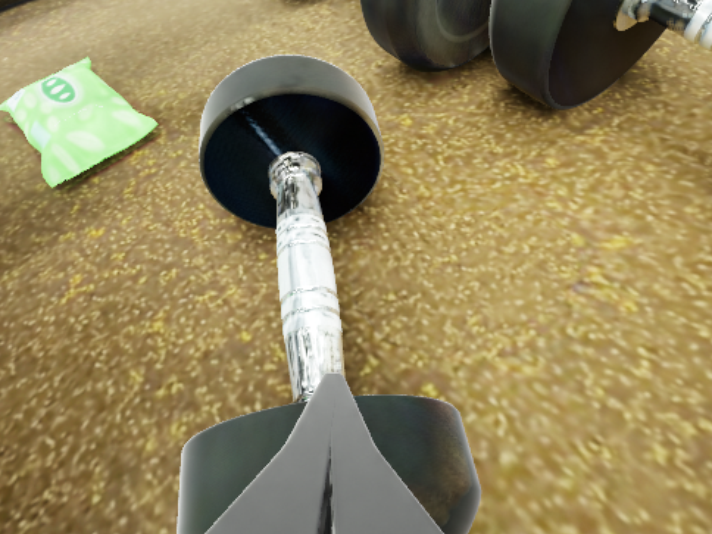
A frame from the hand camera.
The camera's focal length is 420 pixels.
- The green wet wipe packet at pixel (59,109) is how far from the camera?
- 337mm
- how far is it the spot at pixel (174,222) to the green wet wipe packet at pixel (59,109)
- 146mm
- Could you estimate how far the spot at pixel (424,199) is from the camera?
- 309mm
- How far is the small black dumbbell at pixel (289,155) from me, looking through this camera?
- 243mm
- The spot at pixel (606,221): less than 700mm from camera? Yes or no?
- yes
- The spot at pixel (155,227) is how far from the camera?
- 306mm
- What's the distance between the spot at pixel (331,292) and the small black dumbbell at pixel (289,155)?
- 90mm
